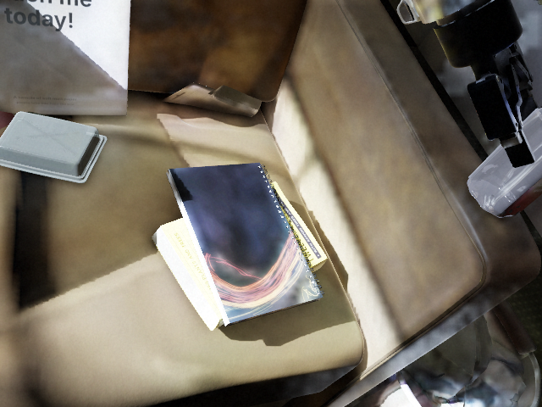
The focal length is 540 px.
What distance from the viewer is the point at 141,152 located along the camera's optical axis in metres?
0.78

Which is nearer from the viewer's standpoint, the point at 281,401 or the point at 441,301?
the point at 441,301

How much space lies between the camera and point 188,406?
27.05 inches

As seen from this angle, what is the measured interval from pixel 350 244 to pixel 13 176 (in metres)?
0.48

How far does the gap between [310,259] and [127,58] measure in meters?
0.40

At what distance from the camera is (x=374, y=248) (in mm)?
768

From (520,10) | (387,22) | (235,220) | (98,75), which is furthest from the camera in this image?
(520,10)

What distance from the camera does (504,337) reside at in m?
1.15

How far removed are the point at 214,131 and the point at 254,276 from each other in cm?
32.2

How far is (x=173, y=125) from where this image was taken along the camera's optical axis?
2.856 ft

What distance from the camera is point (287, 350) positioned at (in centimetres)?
70.9

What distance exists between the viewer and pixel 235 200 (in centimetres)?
72.6

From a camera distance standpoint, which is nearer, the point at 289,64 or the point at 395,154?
the point at 395,154

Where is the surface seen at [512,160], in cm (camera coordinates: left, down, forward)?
(-24.7, -4.4, 55.0)

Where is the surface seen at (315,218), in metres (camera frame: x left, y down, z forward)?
(-0.074, 0.025, 0.900)

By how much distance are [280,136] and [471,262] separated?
0.47 metres

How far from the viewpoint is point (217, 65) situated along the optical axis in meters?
0.91
